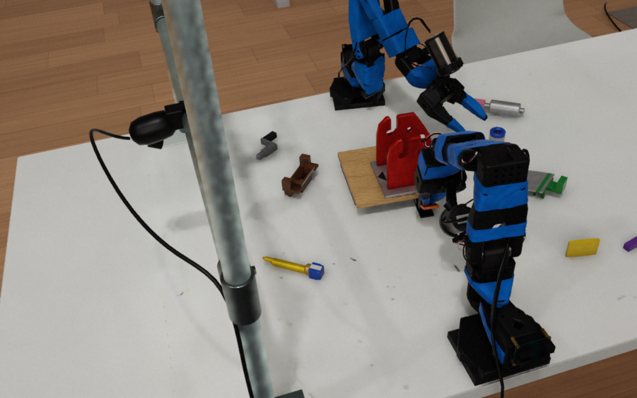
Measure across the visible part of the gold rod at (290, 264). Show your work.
Actual size ≈ 9.6 cm
Edge pixels: (262, 258), (324, 273)
Size in pixels = √((324 - 262)² + (273 - 258)²) = 64 px
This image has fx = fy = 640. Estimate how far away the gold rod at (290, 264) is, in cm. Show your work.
Depth = focal length × actual size / size in pixels = 640 × 9.6 / 64 = 96.0 cm
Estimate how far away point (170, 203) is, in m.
1.069
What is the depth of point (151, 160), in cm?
116.9
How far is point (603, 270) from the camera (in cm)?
89.2
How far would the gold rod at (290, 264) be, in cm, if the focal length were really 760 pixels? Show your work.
Depth = focal length × actual size / size in pixels = 760 × 9.6 / 64 = 114.0 cm
